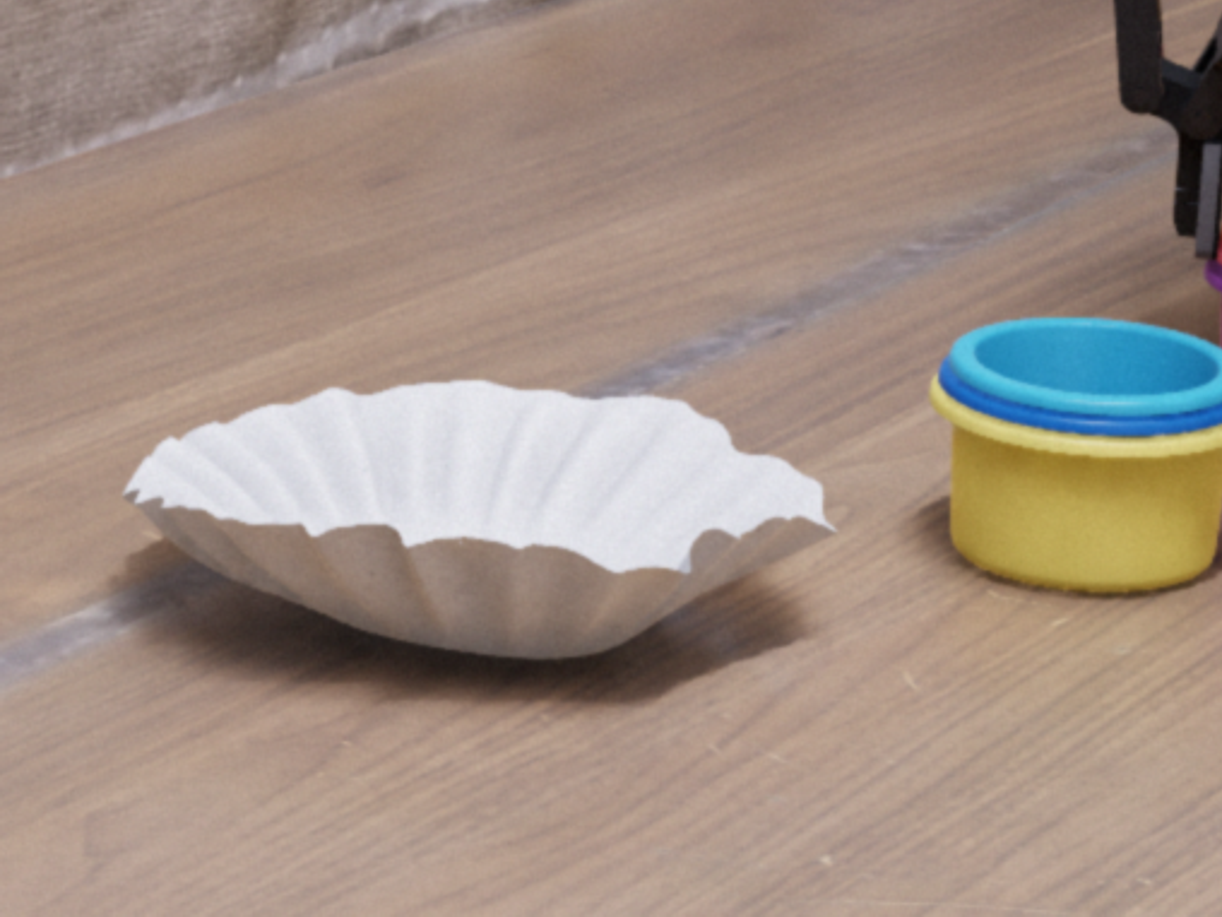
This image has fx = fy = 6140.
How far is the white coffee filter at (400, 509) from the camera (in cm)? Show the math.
True size ~ 17.2 cm
Edges: (127, 483), (803, 548)
Size in pixels = sqrt((803 - 127)**2 + (548 - 483)**2) = 679 px
Distance from the camera = focal length * true size / size in pixels = 6140 * 17.2 / 679 = 155.5 cm
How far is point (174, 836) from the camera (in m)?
1.408
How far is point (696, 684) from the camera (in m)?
1.528
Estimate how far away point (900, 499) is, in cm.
168.0
